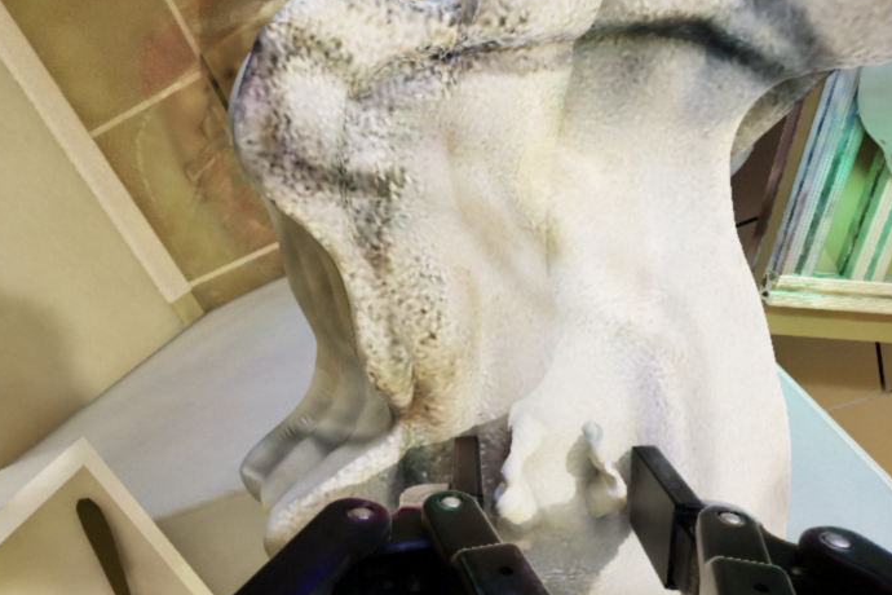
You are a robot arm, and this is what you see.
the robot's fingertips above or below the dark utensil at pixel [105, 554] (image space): above
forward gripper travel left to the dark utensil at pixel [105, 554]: 16.3 cm
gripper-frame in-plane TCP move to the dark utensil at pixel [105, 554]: 25.0 cm left, 14.7 cm down
